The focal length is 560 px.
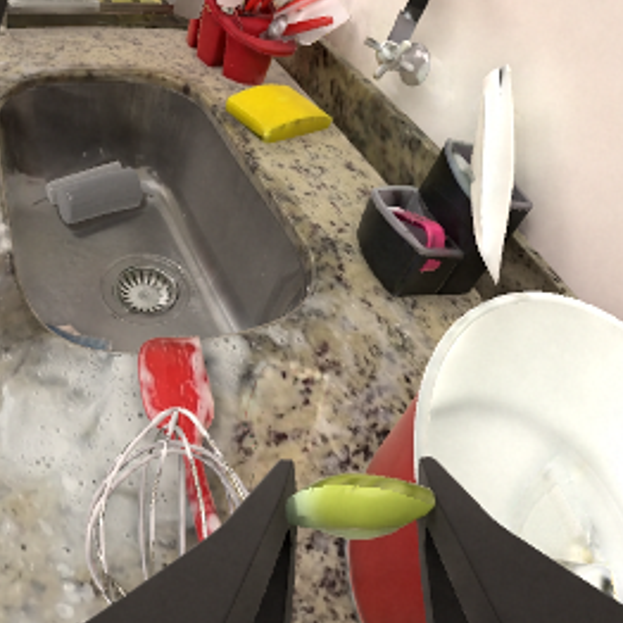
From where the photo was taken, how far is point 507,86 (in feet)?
1.456

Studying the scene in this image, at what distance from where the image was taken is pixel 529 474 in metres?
0.436

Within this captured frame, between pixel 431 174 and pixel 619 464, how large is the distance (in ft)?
1.085

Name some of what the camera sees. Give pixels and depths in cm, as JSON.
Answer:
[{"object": "wire whisk", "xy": [172, 448], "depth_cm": 27.4}, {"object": "white utensil", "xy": [491, 179], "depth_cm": 45.8}, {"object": "yellow sponge", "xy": [265, 108], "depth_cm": 64.3}, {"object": "green food scrap", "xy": [353, 517], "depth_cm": 8.9}]

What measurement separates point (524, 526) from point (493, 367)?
0.132 meters

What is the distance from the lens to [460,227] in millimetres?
505

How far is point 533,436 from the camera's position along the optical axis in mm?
465

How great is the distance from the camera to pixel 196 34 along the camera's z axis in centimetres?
73.6

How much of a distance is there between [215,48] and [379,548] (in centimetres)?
66.8

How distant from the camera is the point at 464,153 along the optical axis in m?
0.535

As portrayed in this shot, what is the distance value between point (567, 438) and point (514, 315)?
0.168 m

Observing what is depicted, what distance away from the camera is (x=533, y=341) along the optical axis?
41.1 centimetres

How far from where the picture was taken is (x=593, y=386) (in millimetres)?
428

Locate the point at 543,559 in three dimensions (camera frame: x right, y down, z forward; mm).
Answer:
(30, 33, 64)

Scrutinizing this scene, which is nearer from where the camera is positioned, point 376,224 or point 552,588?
point 552,588

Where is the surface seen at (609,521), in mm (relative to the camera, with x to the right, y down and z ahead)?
(263, 190, 424)
